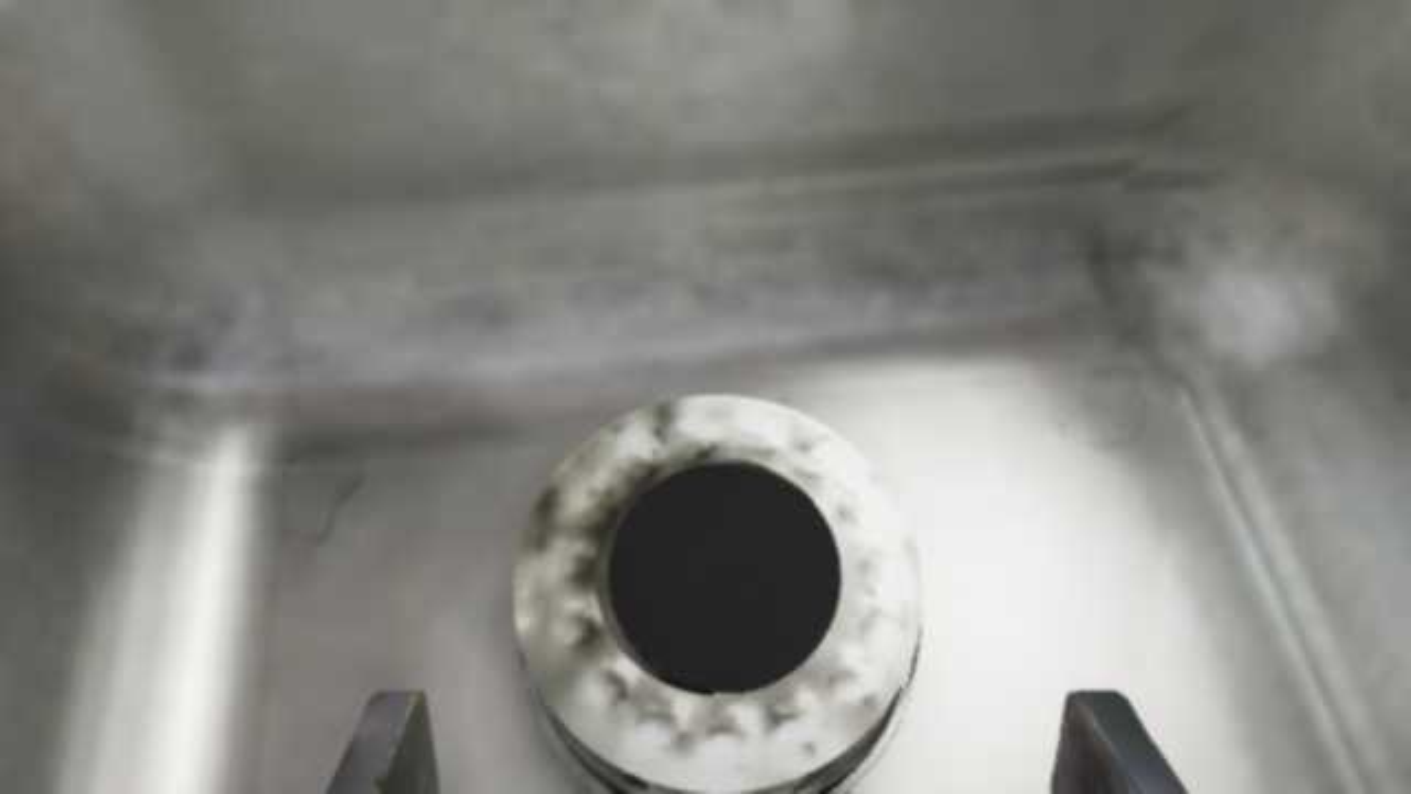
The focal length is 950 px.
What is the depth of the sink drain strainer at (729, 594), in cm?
17.0
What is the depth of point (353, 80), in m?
0.174
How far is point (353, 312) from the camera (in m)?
0.217
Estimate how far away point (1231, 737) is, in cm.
18.7
